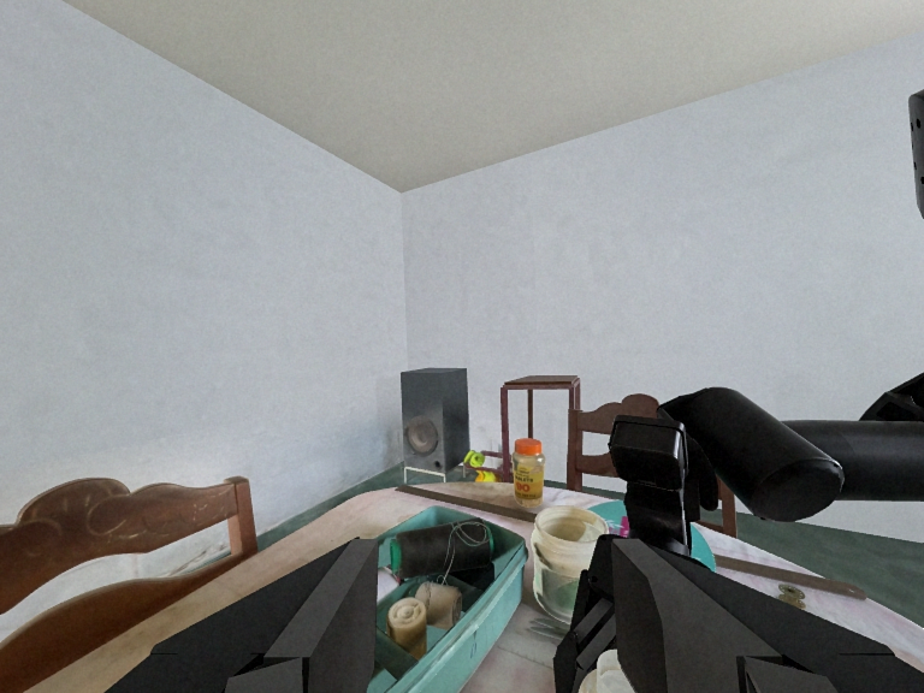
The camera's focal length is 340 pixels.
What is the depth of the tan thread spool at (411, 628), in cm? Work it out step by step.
True size ~ 3.6 cm
Endpoints: (386, 628), (427, 628)
Apparent size = 427 - 386 = 41 px
Depth = focal length * true size / apparent size = 340 * 3.6 / 41 = 29.9 cm
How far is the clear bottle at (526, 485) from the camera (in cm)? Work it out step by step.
True size ~ 9.4 cm
Endpoints: (526, 507), (528, 453)
Apparent size = sqrt((528 - 526)**2 + (507 - 453)**2) = 54 px
Depth = focal length * true size / apparent size = 340 * 9.4 / 54 = 59.2 cm
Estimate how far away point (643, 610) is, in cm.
6.6
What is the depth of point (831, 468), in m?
0.276
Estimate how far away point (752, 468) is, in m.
0.294
